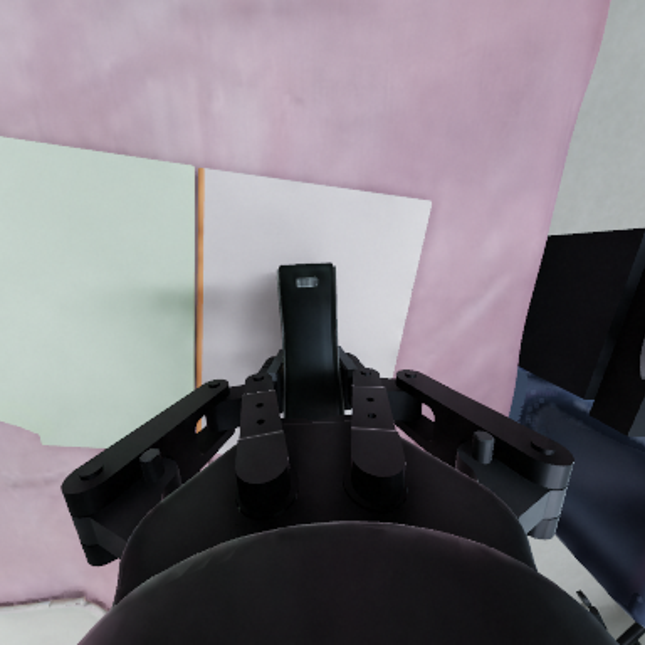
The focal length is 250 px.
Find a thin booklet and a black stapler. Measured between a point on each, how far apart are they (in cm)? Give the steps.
Thin booklet: at (54, 249), depth ≈ 15.9 cm
Black stapler: at (299, 298), depth ≈ 12.1 cm
Offset in the image plane ≈ 16.2 cm
Depth offset = 15.9 - 12.1 = 3.8 cm
Distance = √(offset in the image plane² + depth offset²) = √(16.2² + 3.8²) = 16.6 cm
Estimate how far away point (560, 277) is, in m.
0.238
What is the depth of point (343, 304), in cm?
17.9
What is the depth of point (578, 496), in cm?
32.5
